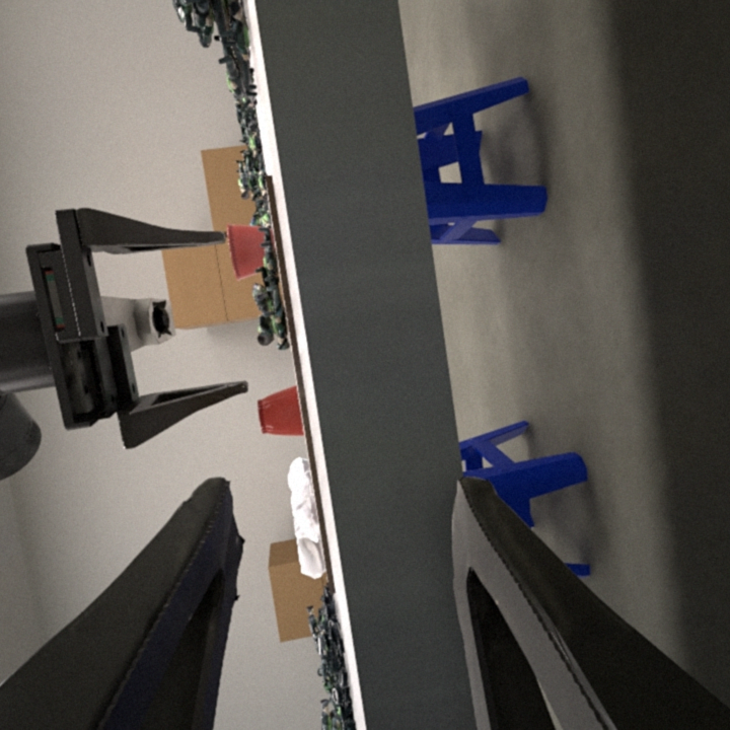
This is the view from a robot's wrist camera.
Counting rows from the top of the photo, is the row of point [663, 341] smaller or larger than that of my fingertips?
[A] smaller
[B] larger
[A]
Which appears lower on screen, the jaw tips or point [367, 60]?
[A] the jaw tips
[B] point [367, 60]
[A]
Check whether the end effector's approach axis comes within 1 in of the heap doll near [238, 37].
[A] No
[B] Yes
[A]
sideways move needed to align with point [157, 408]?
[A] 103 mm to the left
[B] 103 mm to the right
[A]
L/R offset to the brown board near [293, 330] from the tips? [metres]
0.017 m to the left
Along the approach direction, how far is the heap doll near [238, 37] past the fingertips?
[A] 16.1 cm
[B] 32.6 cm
[A]
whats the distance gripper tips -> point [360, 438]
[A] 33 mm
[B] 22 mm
[B]
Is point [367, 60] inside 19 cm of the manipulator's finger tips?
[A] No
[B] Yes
[B]
